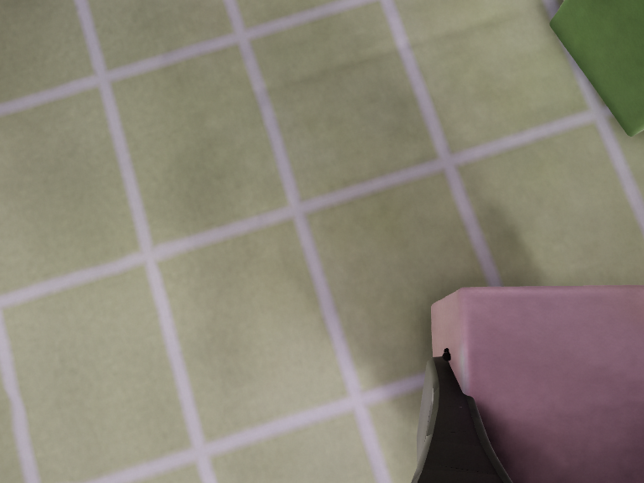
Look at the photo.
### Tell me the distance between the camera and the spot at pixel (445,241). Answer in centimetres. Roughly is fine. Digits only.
14

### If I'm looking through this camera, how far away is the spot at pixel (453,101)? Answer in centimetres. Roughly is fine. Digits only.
15

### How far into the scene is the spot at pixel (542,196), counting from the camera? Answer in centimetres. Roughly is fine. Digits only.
14

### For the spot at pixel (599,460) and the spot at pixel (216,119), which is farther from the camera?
spot at pixel (216,119)

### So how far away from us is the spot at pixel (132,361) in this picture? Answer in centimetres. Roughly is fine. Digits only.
14

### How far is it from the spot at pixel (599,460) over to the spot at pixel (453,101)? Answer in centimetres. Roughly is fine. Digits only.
9

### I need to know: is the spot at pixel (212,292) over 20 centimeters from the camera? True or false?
false

